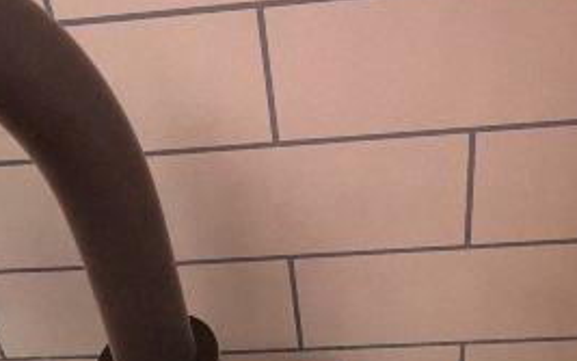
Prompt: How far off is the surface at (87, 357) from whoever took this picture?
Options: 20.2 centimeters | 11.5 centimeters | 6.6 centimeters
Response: 20.2 centimeters

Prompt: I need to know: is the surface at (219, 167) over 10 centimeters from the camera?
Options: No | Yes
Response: Yes

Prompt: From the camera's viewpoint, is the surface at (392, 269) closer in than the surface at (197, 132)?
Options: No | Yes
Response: No

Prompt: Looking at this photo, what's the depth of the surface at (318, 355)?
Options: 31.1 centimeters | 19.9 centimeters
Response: 19.9 centimeters

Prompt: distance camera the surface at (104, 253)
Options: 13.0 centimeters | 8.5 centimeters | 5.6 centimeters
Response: 13.0 centimeters

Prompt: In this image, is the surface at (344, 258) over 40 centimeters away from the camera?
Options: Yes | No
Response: No

